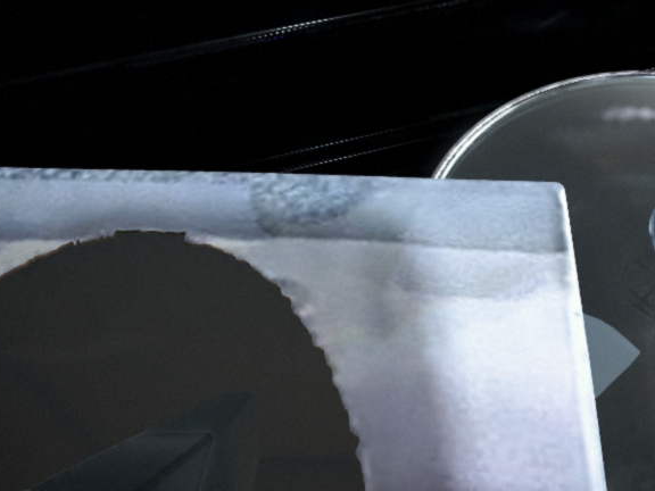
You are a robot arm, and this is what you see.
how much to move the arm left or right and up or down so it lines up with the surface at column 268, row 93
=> Relative to where the gripper currently aims, the surface at column 268, row 93 lies 0.095 m left and 0.031 m up.
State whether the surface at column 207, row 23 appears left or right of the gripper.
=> The lateral correction needed for the surface at column 207, row 23 is to the left.
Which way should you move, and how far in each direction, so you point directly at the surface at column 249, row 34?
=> For a straight-on approach to the surface at column 249, row 34, shift the end effector 0.099 m left and 0.064 m up.
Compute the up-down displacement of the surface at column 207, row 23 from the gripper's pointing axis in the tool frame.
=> From the hand camera's perspective, the surface at column 207, row 23 is offset from the gripper centerline by 0.070 m up.
